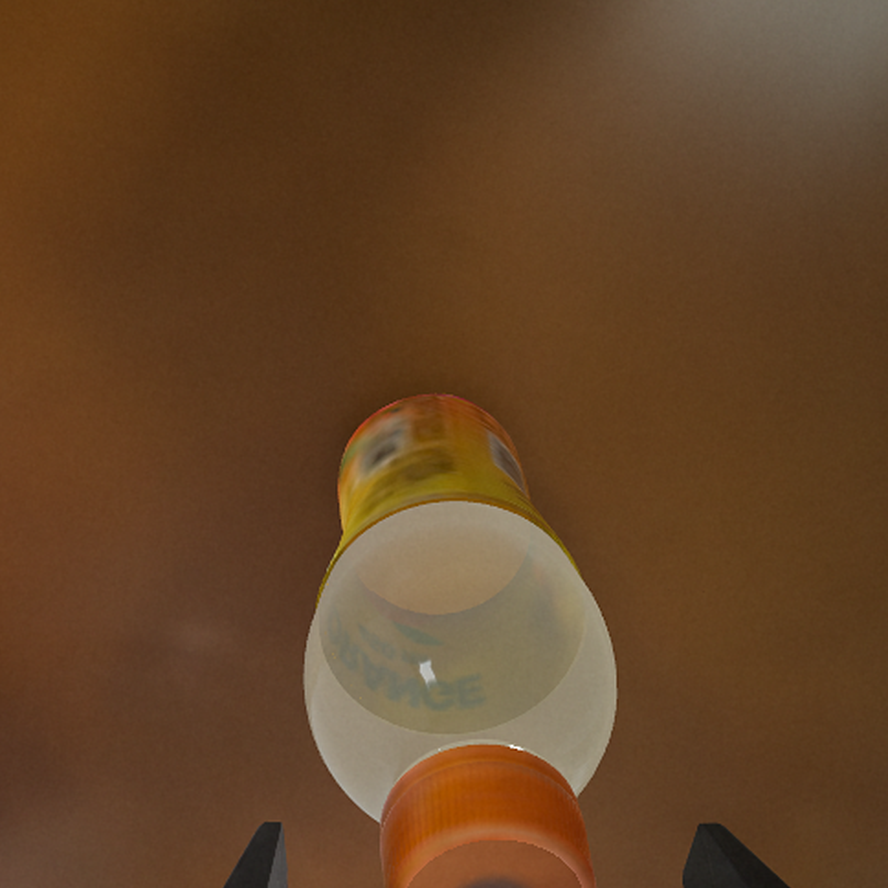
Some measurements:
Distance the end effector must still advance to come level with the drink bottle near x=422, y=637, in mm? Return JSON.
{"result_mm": 32}
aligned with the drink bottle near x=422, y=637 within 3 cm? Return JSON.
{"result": true}
